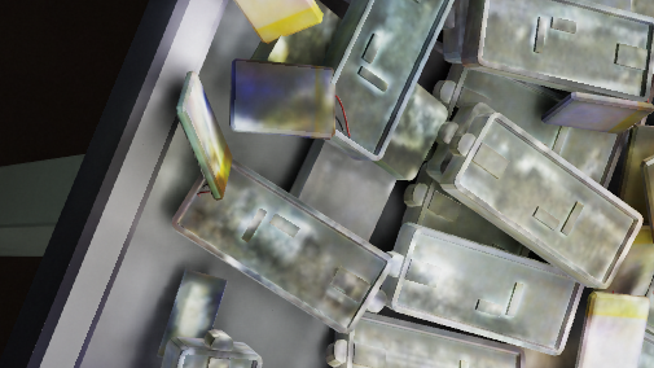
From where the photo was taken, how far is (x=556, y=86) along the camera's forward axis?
562 mm

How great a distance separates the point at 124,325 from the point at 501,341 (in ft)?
0.394

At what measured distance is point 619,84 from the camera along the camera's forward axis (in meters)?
0.568

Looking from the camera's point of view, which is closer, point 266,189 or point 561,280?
point 266,189

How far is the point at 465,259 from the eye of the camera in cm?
55.7

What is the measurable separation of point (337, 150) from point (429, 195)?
0.105 feet

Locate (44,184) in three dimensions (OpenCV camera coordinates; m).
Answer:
(-0.148, 0.000, 1.009)

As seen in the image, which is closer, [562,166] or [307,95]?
[307,95]

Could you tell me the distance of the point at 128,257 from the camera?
533mm

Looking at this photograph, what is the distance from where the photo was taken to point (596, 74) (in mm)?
565

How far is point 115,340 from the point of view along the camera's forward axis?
53.1 cm

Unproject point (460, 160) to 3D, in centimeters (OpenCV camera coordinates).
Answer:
(3.8, -0.7, 54.8)

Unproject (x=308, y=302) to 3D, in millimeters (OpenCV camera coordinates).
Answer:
(-5, 33, 532)

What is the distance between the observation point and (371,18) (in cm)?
53.5

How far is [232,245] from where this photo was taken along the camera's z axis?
53.2 centimetres

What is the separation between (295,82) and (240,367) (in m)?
0.078

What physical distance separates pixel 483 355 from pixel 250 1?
0.427ft

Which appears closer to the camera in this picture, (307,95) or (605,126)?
(307,95)

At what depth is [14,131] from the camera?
1.210 meters

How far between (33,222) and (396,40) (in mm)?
491

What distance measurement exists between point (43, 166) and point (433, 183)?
500 mm
